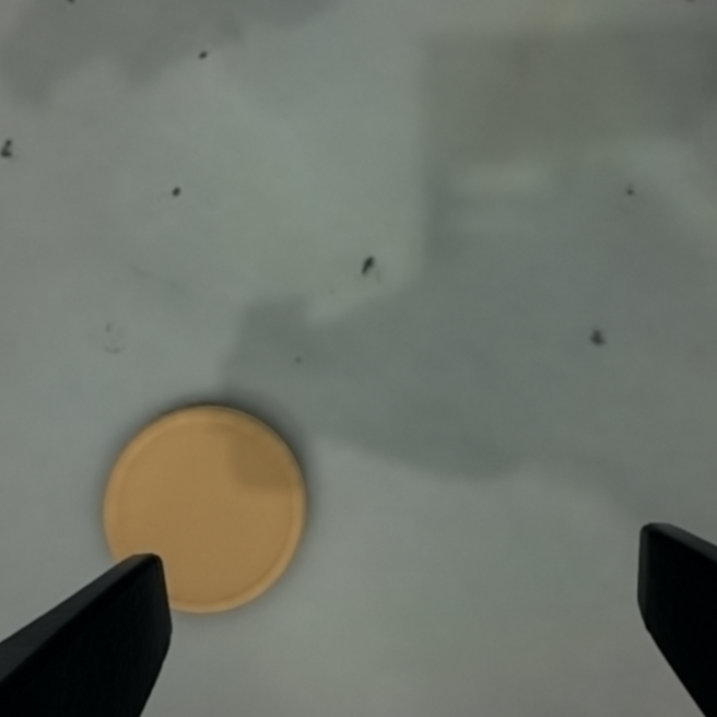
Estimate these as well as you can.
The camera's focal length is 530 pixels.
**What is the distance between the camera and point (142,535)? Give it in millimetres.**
195mm

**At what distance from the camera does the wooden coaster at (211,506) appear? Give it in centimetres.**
19.4cm

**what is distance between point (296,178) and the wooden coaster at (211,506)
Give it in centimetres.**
12.7cm

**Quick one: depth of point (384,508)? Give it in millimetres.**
199mm

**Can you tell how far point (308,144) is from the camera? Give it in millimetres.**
206mm

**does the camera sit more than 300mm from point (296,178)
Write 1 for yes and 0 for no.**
0

